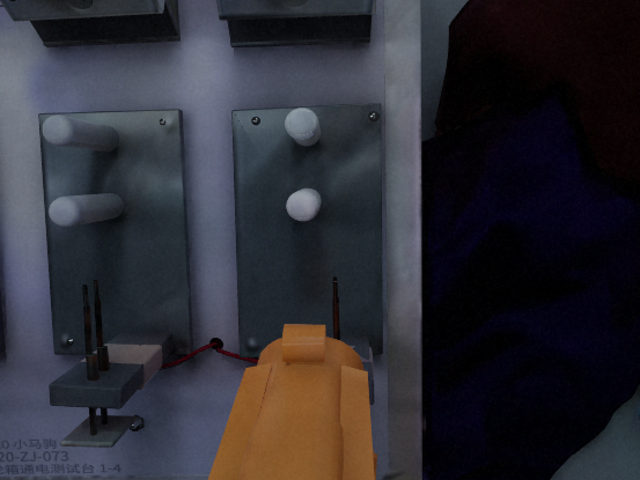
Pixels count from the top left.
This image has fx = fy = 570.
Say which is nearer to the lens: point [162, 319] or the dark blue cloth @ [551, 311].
Point [162, 319]

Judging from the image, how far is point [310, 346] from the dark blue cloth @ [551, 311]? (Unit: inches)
Approximately 9.9 inches

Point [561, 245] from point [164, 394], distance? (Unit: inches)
Approximately 8.8 inches

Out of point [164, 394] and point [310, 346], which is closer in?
Point [310, 346]

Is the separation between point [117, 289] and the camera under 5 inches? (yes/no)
No

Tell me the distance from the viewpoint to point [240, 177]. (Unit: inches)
Approximately 10.7 inches

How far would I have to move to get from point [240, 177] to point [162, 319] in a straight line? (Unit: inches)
Approximately 3.2 inches

